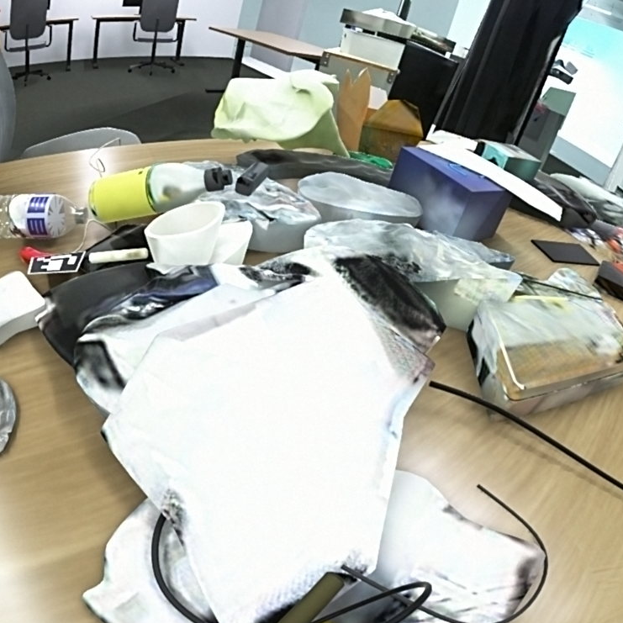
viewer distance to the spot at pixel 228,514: 24.6 cm
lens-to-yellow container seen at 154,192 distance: 44.7 cm
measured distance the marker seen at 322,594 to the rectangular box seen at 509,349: 31.1 cm
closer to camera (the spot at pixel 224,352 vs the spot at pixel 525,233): the spot at pixel 224,352
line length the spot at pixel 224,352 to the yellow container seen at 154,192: 25.5 cm
